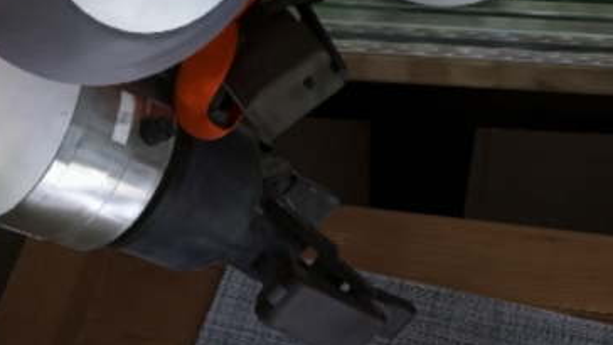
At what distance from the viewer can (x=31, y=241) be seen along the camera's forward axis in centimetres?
84.3

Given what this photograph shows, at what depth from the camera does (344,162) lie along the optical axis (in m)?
1.682

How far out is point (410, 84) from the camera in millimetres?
865

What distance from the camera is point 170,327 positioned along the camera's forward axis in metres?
0.783

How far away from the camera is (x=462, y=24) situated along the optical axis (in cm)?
79.6

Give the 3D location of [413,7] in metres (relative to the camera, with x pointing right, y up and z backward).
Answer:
(0.090, 0.139, -0.815)

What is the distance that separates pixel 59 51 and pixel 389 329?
0.903 ft

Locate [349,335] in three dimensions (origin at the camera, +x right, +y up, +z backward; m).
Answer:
(0.019, -0.073, -0.423)

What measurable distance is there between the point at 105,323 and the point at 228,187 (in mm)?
426

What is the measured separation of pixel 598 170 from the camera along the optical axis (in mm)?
1646

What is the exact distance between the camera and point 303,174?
65.71 inches

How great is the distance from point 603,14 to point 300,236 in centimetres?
46.0

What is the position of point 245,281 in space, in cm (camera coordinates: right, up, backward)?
(-5.2, -9.3, -80.1)

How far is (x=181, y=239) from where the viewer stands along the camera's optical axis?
400mm

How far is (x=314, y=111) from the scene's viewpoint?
2.983 feet

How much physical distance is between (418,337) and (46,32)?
0.570 m
